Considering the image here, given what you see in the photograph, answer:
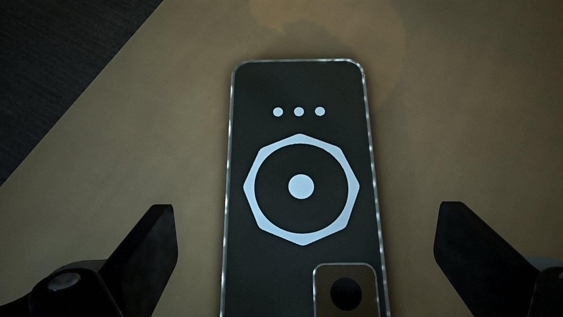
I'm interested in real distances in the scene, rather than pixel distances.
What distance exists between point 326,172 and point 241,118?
5.3cm

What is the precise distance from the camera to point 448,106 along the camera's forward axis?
19.5 cm

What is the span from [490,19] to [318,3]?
0.350ft

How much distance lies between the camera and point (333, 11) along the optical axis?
220 millimetres

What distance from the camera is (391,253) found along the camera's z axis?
16.8 centimetres

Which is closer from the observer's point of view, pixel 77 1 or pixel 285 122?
pixel 285 122

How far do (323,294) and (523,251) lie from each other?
100 mm

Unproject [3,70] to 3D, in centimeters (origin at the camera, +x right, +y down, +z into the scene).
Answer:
(-86.0, -27.2, 107.7)

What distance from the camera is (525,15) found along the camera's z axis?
0.216 metres

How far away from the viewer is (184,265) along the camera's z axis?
168mm

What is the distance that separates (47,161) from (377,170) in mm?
177

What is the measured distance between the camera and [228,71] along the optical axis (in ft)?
0.677

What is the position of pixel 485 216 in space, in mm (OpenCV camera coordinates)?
(102, 29, 174)

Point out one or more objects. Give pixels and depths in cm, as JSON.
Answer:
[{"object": "grey phone", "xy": [317, 137], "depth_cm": 17.9}]

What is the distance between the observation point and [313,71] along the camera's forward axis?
19.2 centimetres

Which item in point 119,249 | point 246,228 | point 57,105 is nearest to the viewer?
point 119,249

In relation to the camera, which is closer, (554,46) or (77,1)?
(554,46)

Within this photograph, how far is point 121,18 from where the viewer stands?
1.139 metres
